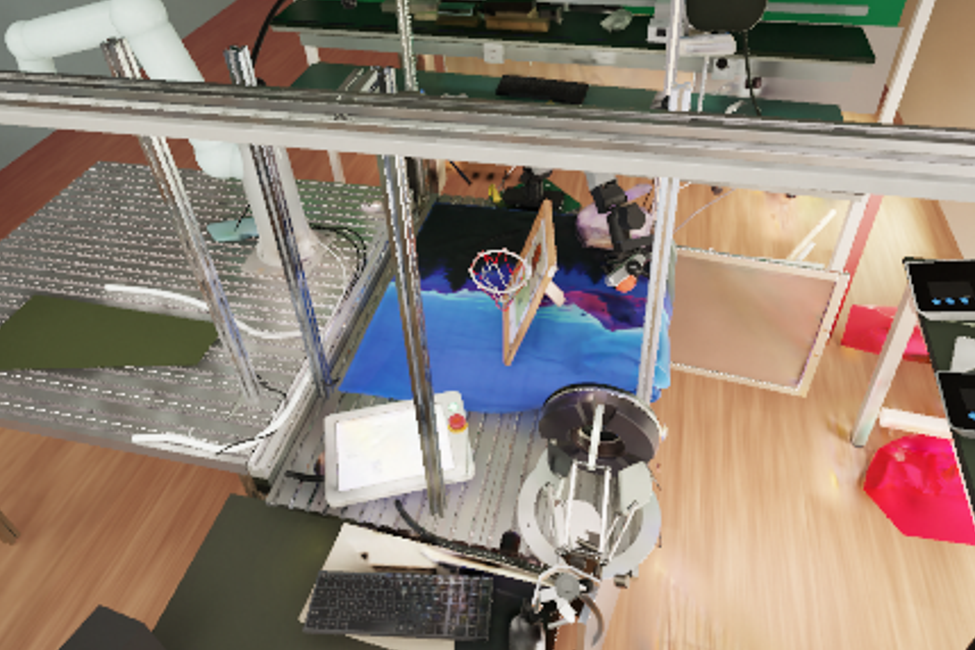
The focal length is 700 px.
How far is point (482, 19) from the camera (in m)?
2.82
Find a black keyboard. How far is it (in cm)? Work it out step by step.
Pixel: (378, 610)
Edges: (311, 600), (490, 609)
Apparent size = √((490 − 311)² + (609 − 600)²) = 179 px
Real size ≈ 34.2 cm
Depth = focal length × real size / apparent size = 700 × 34.2 / 179 = 133.7 cm
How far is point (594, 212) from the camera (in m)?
2.17
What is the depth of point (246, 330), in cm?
181.6
